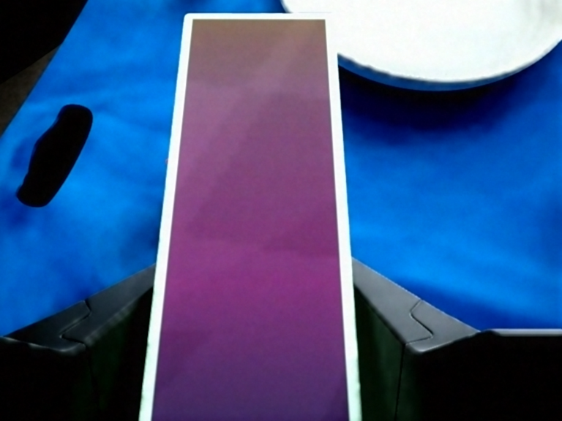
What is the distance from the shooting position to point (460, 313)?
0.227 metres

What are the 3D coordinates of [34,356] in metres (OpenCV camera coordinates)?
(-0.030, 0.018, 0.055)

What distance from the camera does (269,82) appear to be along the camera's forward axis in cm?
10.3

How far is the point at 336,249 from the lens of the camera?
8.6 centimetres

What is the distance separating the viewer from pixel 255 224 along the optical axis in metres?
0.088

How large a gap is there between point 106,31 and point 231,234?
0.893 ft

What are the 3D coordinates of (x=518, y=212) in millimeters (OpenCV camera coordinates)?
(134, 1, 251)

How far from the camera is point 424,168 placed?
0.859 ft

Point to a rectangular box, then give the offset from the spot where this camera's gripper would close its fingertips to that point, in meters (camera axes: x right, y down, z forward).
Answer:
(254, 167), offset (0.001, -0.026, -0.025)

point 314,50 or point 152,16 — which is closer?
point 314,50

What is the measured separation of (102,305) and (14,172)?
220mm

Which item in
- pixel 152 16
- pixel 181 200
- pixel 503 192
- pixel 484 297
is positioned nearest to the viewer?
pixel 181 200

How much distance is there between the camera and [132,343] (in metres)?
0.082

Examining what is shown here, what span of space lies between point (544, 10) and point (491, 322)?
0.711 feet

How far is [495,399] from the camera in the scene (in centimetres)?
4.6

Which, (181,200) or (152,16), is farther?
(152,16)

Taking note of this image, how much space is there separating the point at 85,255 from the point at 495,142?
0.246 meters

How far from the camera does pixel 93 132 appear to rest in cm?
27.0
